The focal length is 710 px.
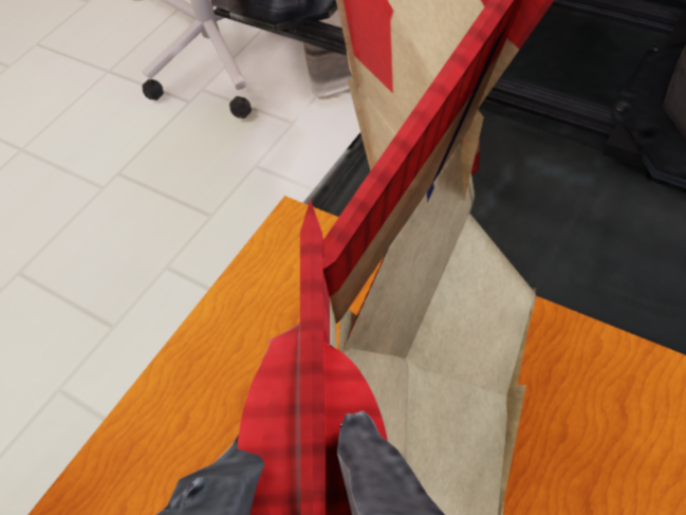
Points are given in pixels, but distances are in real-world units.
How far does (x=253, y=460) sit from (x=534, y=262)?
1.691 ft

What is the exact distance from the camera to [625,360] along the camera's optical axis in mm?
439

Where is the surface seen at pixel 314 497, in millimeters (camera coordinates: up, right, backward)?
(-39, -5, -115)

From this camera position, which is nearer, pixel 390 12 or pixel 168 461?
pixel 390 12

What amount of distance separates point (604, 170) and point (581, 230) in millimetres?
73

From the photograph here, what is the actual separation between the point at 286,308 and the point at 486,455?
0.683 ft

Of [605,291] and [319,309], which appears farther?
[605,291]

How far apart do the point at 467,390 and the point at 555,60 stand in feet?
1.745

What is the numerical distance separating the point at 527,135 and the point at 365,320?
0.525m

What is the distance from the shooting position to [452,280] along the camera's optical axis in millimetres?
299

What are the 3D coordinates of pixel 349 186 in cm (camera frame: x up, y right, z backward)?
(6.7, 0.6, -67.6)

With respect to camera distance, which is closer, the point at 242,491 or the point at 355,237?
the point at 242,491

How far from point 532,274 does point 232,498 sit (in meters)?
0.519

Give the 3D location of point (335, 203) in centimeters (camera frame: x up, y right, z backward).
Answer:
(5.0, -0.7, -66.5)

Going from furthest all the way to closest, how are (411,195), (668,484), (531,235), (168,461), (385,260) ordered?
(531,235), (168,461), (668,484), (385,260), (411,195)

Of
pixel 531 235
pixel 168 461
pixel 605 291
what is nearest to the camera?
pixel 168 461

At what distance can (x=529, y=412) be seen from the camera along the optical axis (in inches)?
16.82

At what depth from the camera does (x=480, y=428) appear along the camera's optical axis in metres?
0.322

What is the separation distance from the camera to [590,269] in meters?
0.589

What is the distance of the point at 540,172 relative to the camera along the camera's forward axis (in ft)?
2.155

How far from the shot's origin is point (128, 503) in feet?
1.406

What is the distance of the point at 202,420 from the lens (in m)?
0.454

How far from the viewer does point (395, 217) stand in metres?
0.179
